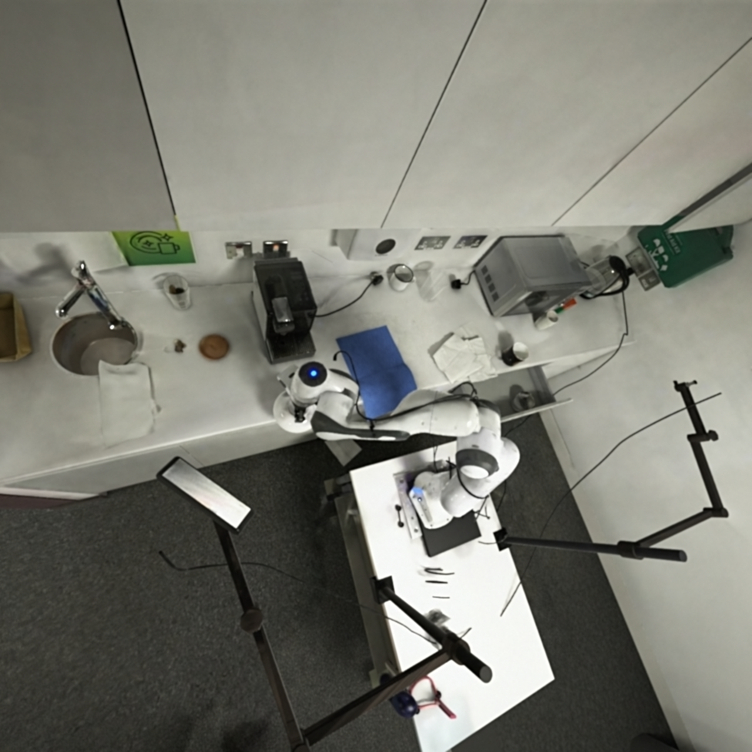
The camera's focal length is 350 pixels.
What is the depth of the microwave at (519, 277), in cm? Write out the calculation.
Real size ≈ 49.0 cm
Edges: (484, 292), (577, 255)
Size in the image = √((577 − 484)² + (292 − 255)²) = 100 px
Distance from the camera = focal length × real size / size in the image = 350 × 49.0 / 100 = 171.5 cm
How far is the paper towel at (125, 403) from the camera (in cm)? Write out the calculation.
Real size ≈ 25.2 cm
Edges: (123, 364), (128, 439)
Size in the image = √((128 − 123)² + (439 − 364)²) = 75 px
Distance from the camera = focal length × real size / size in the image = 350 × 25.2 / 75 = 117.6 cm
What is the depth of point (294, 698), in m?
1.73
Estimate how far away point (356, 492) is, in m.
1.43
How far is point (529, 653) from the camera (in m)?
1.42
